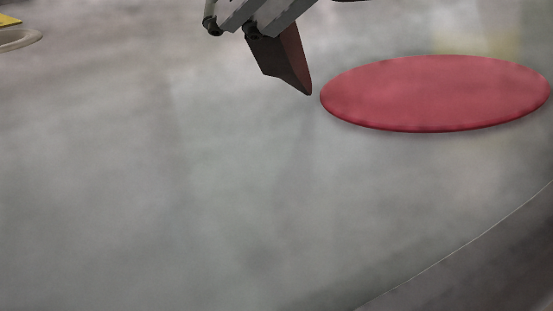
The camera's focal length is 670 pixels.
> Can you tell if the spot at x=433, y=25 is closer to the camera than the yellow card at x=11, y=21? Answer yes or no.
yes
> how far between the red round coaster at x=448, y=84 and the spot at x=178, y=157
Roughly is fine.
Looks like 12 cm.
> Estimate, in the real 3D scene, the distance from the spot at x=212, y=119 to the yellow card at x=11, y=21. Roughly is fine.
About 32 cm.
